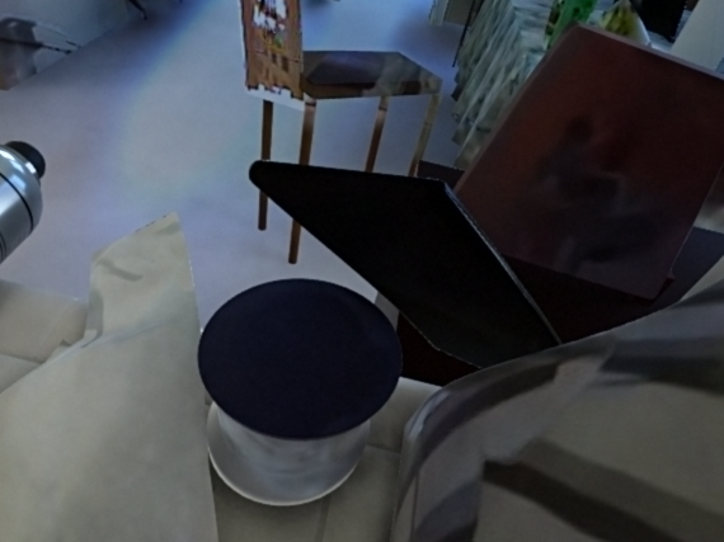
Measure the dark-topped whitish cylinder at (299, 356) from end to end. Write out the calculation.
Real size ≈ 7.6 cm
Edge pixels: (290, 278), (317, 498)
Size in pixels = √((317 − 290)² + (498 − 278)²) = 222 px
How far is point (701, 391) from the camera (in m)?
0.11
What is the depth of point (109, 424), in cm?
16.2
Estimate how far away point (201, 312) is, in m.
1.43
